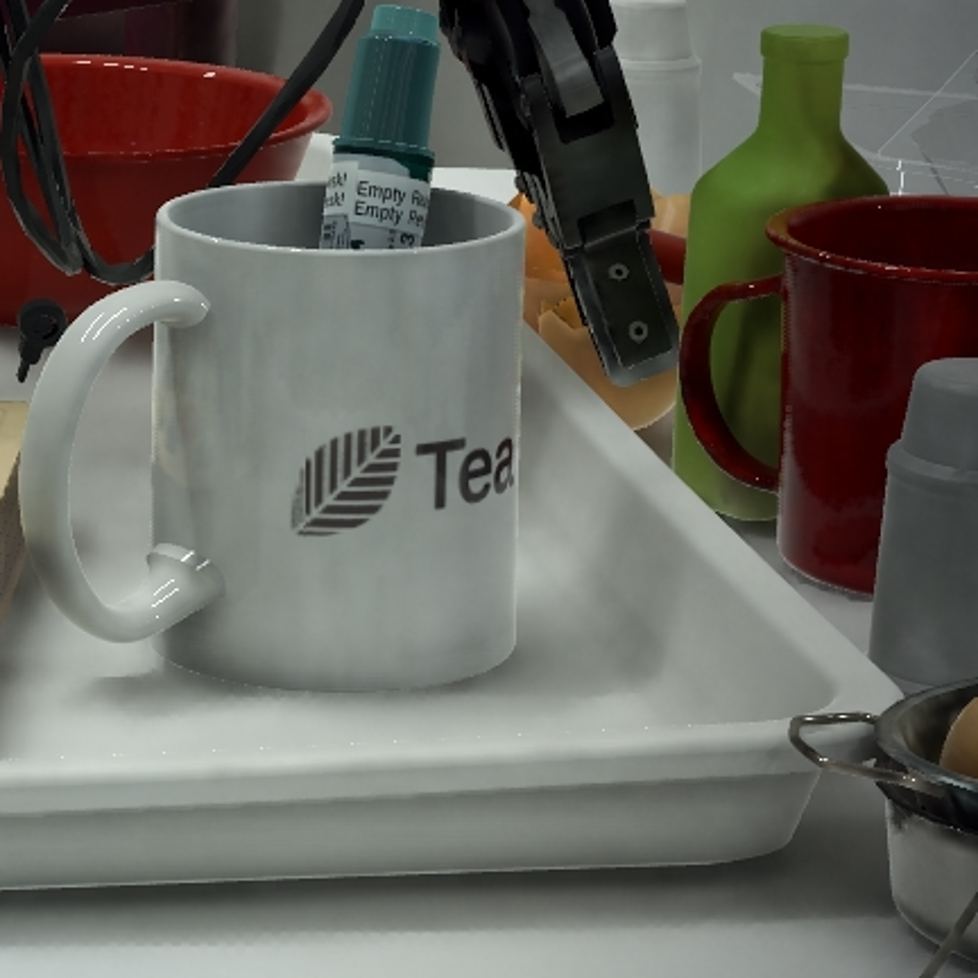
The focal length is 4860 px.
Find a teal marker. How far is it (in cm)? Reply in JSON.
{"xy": [379, 213], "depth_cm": 106.9}
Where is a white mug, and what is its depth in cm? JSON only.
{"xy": [354, 494], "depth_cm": 103.0}
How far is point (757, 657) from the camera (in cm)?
100.0
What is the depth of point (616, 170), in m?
1.21
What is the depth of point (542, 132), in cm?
119.1
